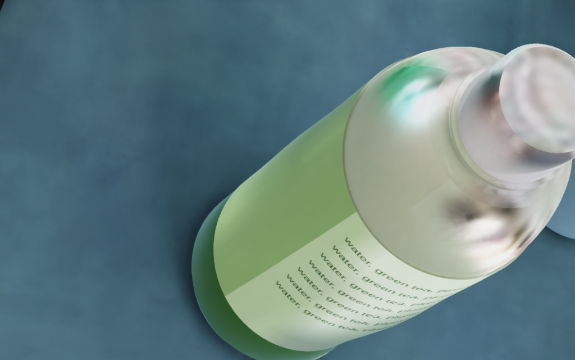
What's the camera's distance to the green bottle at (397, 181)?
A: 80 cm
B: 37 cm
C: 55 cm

C: 55 cm

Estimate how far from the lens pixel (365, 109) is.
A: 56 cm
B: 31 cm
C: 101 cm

A: 56 cm

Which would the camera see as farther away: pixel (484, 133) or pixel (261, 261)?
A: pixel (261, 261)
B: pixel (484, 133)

A: pixel (261, 261)

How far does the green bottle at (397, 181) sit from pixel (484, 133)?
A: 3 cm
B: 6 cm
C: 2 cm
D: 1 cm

A: 3 cm

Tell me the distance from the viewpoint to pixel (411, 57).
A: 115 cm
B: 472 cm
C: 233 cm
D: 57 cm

D: 57 cm

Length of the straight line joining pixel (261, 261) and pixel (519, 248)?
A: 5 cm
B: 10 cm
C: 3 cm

B: 10 cm

